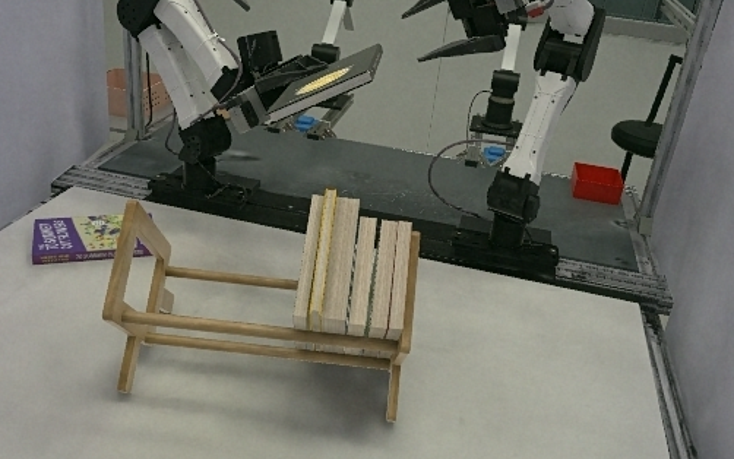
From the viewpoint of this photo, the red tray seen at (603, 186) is 1.631 m away.
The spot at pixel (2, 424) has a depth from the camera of 0.847 m.
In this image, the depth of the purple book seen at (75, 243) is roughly 1.202 m.
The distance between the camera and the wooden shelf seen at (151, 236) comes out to 0.932 m.
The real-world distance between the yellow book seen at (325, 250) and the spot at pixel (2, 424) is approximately 0.437 m.
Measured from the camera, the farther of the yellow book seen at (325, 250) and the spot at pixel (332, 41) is the spot at pixel (332, 41).
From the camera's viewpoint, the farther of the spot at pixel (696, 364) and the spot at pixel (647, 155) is the spot at pixel (647, 155).
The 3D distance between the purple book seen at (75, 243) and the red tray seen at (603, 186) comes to 1.116 m.
